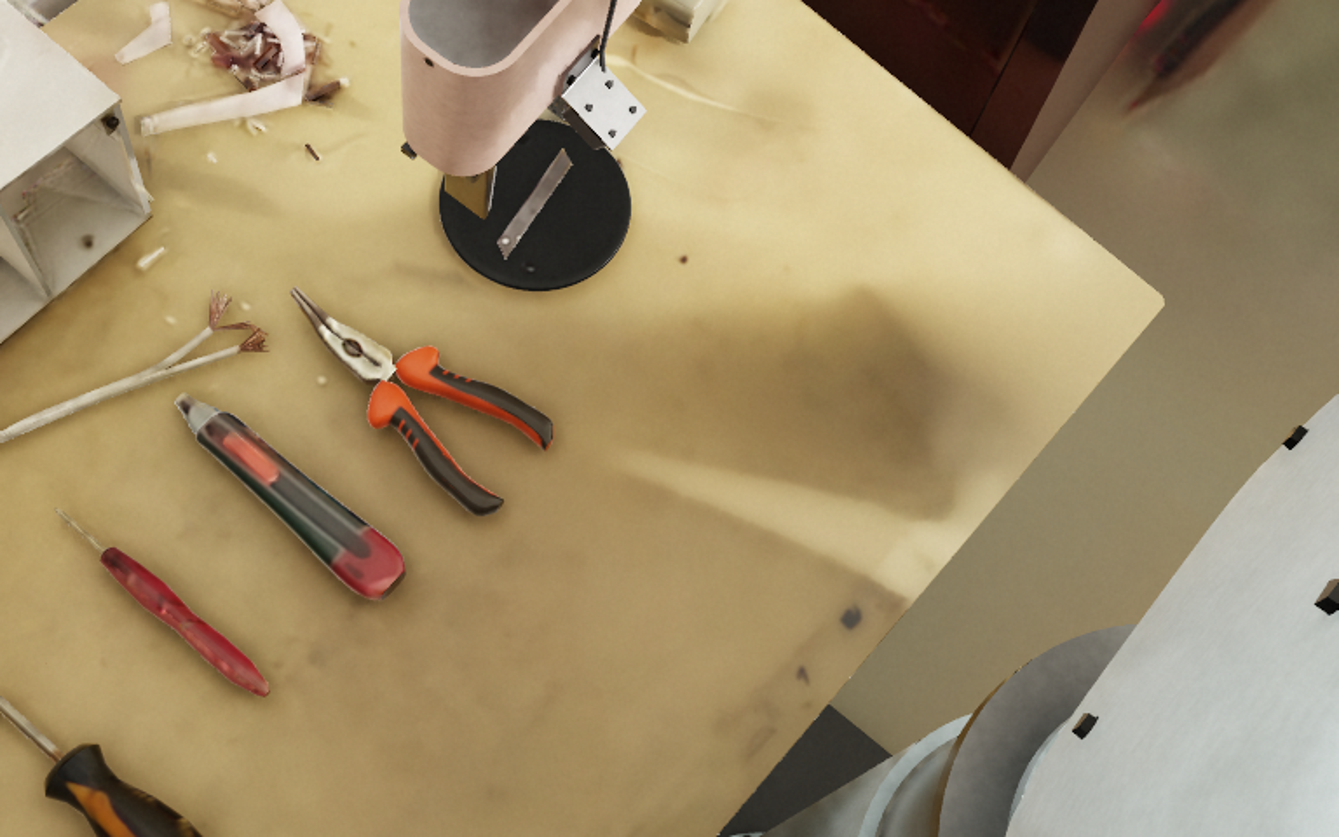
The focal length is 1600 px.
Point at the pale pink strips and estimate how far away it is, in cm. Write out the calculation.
Pixel: (231, 105)
Opposite edges: (141, 133), (303, 88)
Apparent size = √((303 - 141)² + (133 - 88)²) = 168 px
Real size ≈ 9.2 cm
Distance from the camera = focal length · real size / apparent size = 1600 · 9.2 / 168 = 87.6 cm
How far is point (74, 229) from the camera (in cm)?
85.7
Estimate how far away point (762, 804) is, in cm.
149.7
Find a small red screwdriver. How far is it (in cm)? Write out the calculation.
Pixel: (129, 578)
Opposite edges: (56, 507), (266, 695)
Apparent size = √((266 - 56)² + (695 - 507)²) = 282 px
Real size ≈ 14.3 cm
Distance from the camera = focal length · real size / apparent size = 1600 · 14.3 / 282 = 81.1 cm
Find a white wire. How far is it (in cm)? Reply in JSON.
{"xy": [27, 426], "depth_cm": 81.6}
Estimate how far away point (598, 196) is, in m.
0.90
